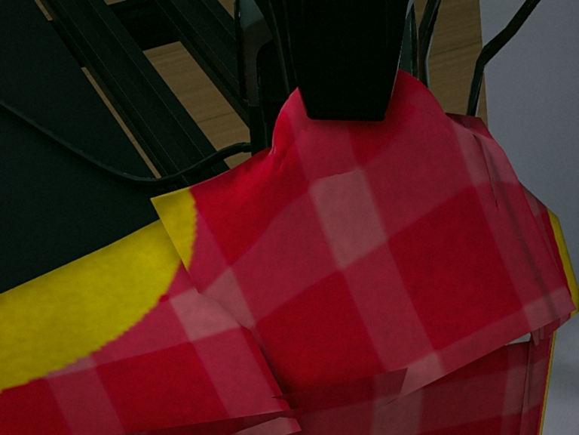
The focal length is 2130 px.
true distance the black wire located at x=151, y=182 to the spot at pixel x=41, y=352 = 83 cm
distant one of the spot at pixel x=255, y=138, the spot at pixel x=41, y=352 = The spot at pixel x=255, y=138
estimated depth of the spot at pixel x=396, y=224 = 55 cm
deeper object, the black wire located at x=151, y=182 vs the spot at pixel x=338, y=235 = The black wire located at x=151, y=182
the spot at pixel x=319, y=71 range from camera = 54 cm
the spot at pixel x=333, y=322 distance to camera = 55 cm
